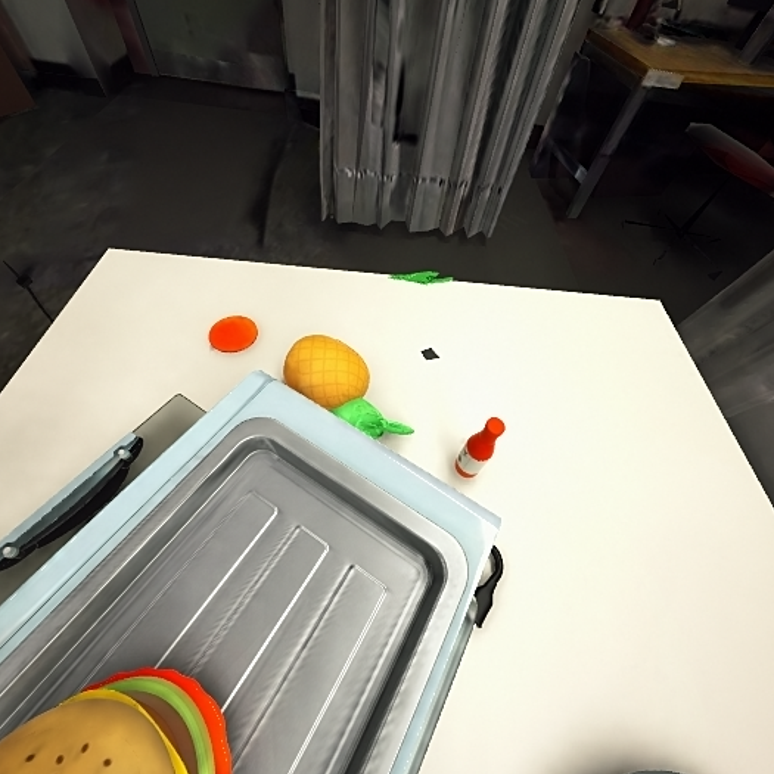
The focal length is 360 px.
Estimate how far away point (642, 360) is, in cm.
54.8
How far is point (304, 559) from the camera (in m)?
0.184
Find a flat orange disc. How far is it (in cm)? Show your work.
Pixel: (230, 330)
Opposite edges: (209, 333), (257, 333)
Size in the image = 257 - 209 = 48 px
True size ≈ 6.1 cm
Depth = focal length * true size / size in the image = 360 * 6.1 / 48 = 45.8 cm
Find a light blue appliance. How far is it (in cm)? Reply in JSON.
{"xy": [27, 552], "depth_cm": 29.5}
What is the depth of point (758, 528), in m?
0.418
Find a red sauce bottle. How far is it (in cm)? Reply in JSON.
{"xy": [481, 447], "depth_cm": 35.3}
